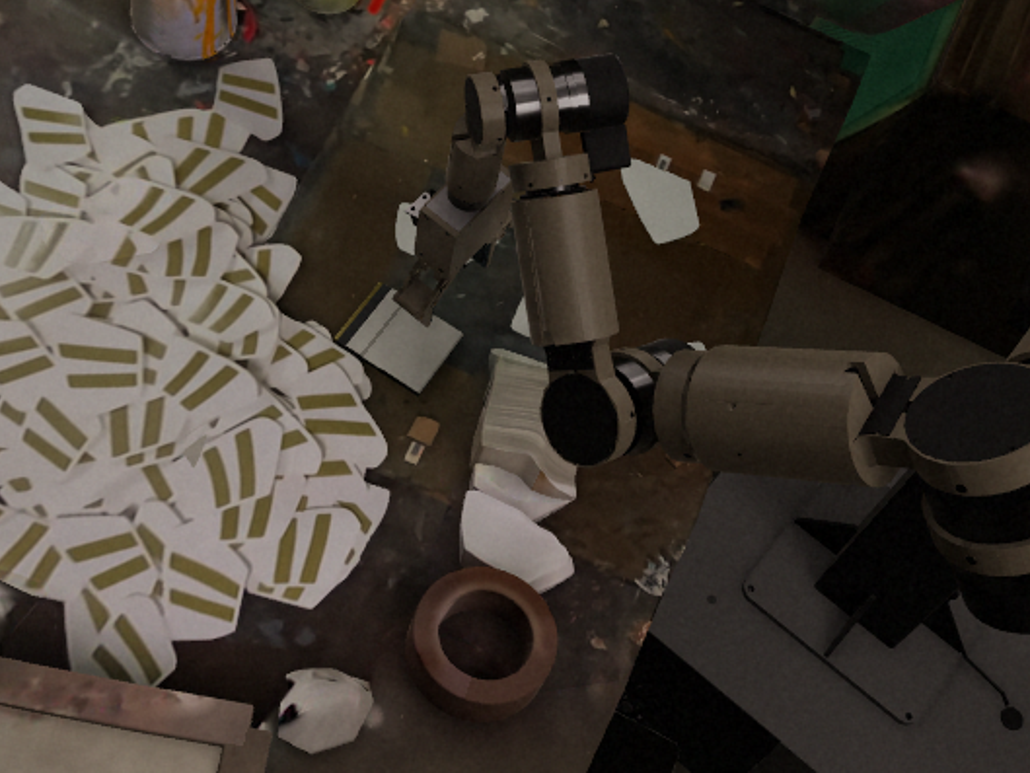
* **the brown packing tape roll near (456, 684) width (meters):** 0.12
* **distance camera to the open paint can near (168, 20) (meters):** 1.69
